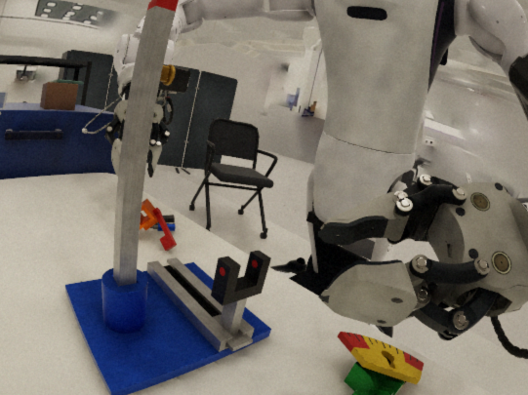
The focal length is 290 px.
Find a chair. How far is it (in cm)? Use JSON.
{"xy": [257, 180], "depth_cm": 218.4}
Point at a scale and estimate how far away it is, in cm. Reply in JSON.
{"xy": [373, 351], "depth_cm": 21.5}
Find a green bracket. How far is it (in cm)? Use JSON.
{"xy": [380, 383], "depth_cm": 20.6}
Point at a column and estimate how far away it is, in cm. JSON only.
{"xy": [164, 0], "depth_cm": 13.4}
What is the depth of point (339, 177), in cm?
57.7
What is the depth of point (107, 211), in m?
0.459
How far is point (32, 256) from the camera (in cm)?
28.7
